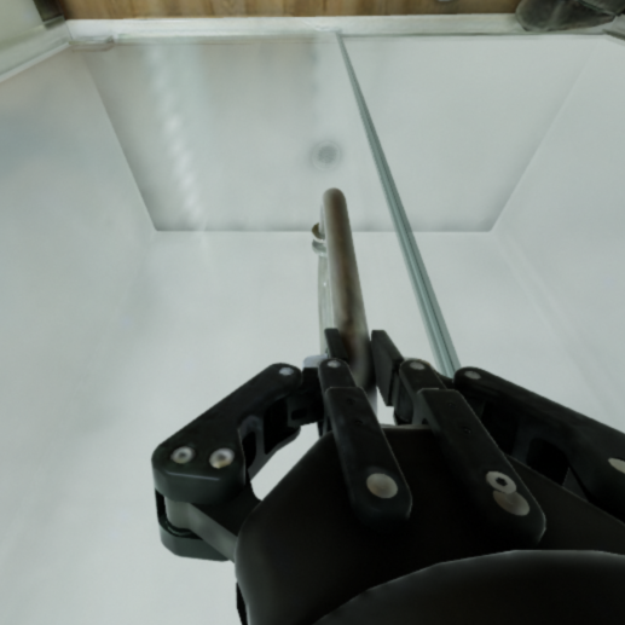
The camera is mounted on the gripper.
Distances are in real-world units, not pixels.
Q1. Could you work out the distance between the spot at (612, 600) and the spot at (445, 450)?
A1. about 2.1 inches

Q2. Which is closest to the camera between the spot at (285, 434) and the spot at (256, 514)?
A2. the spot at (256, 514)

Q3. Depth order question: does the spot at (531, 478) come after the spot at (399, 376) going away from the camera?
A3. no

Q4. What's the depth of the spot at (567, 536) in this frame?
A4. about 2.7 inches

